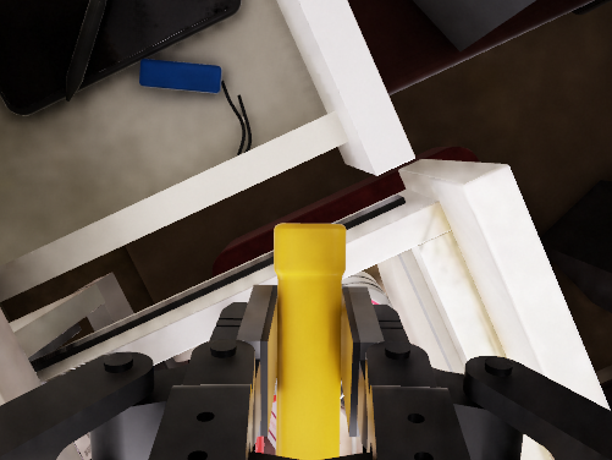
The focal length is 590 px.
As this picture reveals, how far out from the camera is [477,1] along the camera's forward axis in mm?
399

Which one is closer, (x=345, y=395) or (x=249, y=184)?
(x=345, y=395)

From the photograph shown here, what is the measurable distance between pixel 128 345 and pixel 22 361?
0.089m

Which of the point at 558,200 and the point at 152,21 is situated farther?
the point at 558,200

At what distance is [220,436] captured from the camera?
0.080m

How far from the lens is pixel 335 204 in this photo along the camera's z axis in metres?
0.797

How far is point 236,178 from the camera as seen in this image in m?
0.291

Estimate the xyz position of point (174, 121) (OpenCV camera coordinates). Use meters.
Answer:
(-0.082, -0.068, 0.374)

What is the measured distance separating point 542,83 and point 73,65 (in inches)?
29.68

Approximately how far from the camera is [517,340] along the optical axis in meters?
0.256

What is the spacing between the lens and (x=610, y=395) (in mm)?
897

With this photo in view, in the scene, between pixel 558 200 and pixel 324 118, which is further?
pixel 558 200

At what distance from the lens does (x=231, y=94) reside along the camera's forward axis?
14.64 inches

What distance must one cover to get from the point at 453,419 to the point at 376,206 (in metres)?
0.262

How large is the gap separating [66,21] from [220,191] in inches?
6.28

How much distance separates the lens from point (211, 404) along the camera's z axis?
0.286 ft

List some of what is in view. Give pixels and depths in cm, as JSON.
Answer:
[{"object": "black pen", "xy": [97, 9], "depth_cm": 34.8}, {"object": "blue usb stick", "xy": [166, 70], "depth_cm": 36.1}]

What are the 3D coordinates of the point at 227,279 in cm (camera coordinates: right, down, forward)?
(-4.4, 2.8, 33.7)
